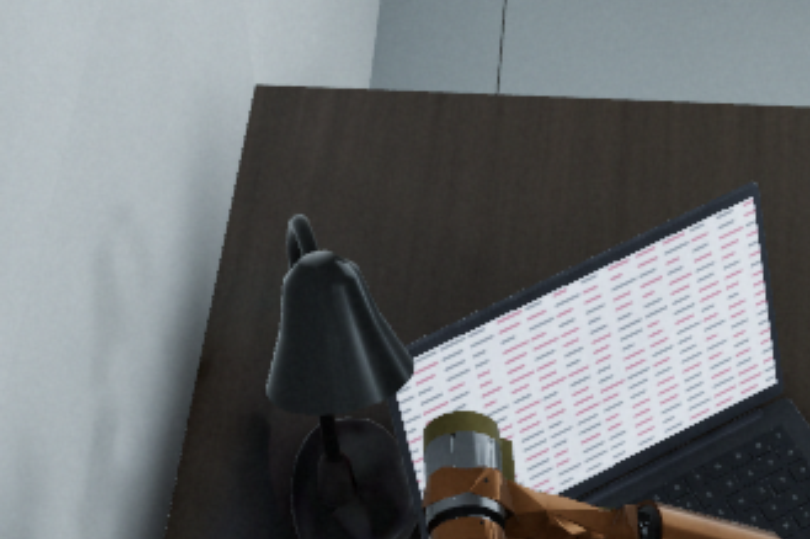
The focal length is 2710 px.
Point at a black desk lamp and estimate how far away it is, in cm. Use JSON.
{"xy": [365, 353], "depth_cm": 169.5}
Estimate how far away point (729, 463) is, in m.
2.098
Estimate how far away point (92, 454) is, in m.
1.808
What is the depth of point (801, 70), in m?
3.353
